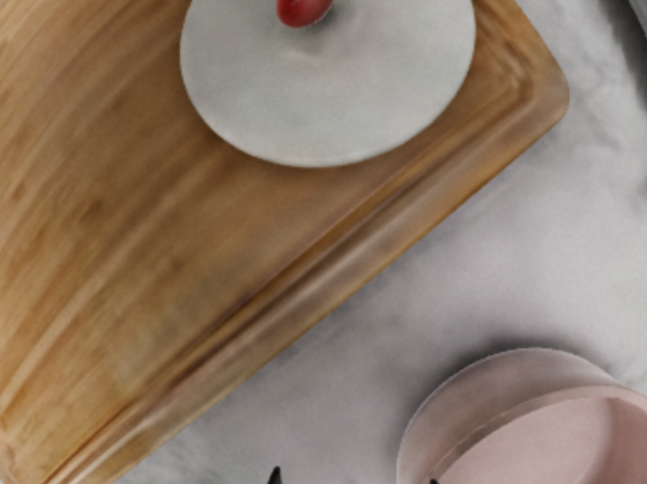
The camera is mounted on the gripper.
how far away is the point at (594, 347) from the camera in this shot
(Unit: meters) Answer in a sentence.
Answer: The point at (594, 347) lies at roughly 0.14 m from the camera.
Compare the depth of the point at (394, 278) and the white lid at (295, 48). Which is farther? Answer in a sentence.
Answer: In this photo, of the point at (394, 278) and the white lid at (295, 48), the more distant one is the point at (394, 278).
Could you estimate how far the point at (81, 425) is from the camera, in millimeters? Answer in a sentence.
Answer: From where the picture was taken, the point at (81, 425) is about 158 mm away.
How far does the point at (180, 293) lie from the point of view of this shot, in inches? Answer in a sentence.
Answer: The depth of the point at (180, 293) is 6 in.
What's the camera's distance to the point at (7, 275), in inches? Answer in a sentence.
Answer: The distance from the camera to the point at (7, 275) is 6 in.
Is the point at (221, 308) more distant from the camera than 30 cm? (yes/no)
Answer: no
